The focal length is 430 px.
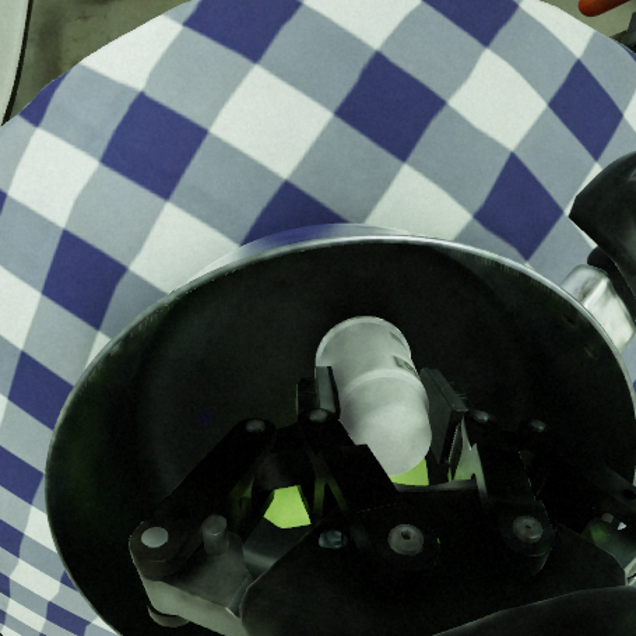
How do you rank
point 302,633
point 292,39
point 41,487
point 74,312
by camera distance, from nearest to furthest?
point 302,633 < point 292,39 < point 74,312 < point 41,487

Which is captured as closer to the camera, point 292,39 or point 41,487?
point 292,39

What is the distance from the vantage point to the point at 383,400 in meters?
0.14

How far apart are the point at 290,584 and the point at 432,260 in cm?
17.1

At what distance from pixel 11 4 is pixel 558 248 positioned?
745 mm

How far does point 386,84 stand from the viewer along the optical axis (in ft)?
0.62

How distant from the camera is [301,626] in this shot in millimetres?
57

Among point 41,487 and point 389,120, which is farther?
point 41,487

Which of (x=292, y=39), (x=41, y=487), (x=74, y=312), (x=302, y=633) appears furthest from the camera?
(x=41, y=487)

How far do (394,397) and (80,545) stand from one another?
144 mm

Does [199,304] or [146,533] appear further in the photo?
[199,304]

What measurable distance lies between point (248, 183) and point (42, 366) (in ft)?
0.52

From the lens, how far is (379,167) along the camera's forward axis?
200 millimetres

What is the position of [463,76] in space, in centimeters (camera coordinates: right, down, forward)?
(7.5, -12.5, 18.8)

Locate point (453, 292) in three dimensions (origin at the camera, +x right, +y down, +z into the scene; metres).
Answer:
(0.070, -0.014, 0.215)

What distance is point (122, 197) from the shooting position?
19.4cm

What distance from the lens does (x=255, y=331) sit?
0.21 meters

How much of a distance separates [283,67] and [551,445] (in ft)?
0.63

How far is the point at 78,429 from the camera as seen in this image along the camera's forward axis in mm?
137

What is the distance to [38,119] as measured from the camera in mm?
177

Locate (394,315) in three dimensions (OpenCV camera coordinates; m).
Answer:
(0.039, -0.002, 0.217)

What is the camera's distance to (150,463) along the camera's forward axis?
0.745ft

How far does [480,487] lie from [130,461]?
18.9cm
